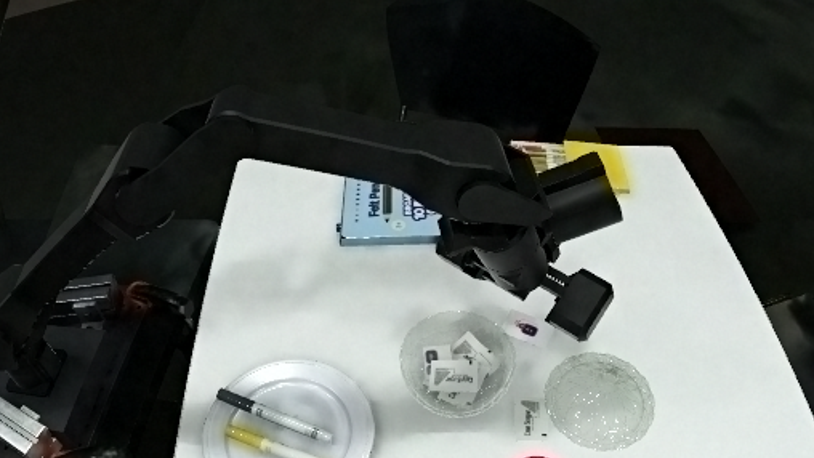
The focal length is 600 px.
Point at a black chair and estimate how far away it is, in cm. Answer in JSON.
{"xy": [526, 66], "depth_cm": 128.1}
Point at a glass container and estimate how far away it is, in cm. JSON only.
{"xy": [449, 327], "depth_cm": 68.1}
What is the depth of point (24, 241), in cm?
82.2
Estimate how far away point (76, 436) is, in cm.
57.8
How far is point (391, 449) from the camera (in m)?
0.617
